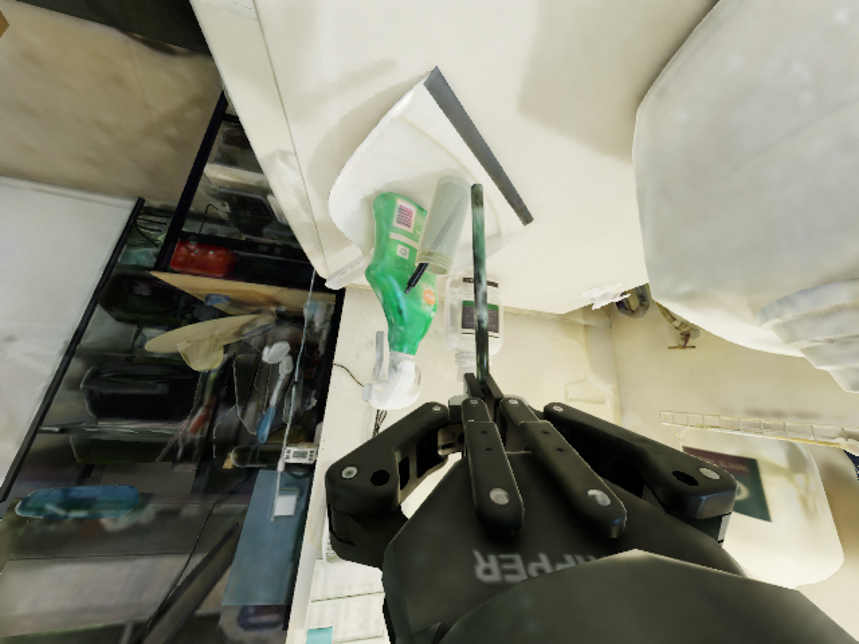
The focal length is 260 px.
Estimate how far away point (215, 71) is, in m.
1.098
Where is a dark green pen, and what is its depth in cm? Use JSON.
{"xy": [481, 307], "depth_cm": 16.0}
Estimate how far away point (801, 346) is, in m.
0.118
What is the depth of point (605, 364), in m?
0.881
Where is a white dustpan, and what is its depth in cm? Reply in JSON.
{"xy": [415, 154], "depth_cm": 27.3}
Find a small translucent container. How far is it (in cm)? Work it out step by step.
Location: (448, 208)
Edge pixels: (430, 273), (456, 176)
Size in the image = √((456 - 430)² + (273 - 176)²) = 100 px
Actual size ≈ 11.0 cm
Distance = focal length · actual size / size in the image = 260 · 11.0 / 100 = 28.6 cm
